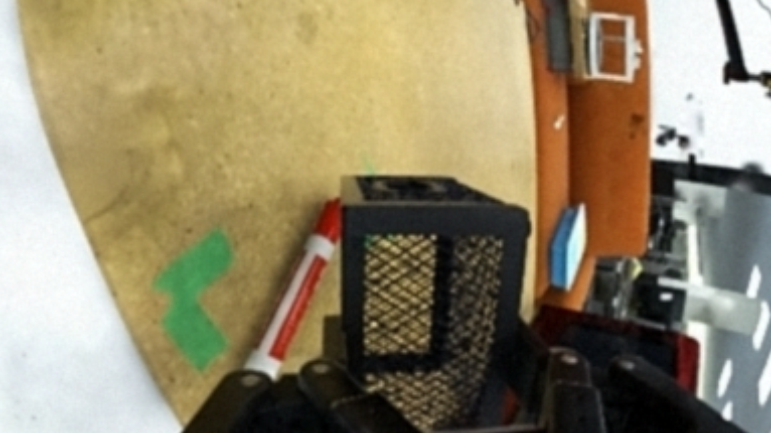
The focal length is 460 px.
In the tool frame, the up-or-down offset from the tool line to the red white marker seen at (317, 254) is 0.005m up.
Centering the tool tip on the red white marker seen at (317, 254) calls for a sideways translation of 0.042m left.
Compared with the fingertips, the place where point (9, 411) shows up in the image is lower.
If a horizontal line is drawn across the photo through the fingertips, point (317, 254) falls above it.
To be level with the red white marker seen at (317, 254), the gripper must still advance 0.097m.
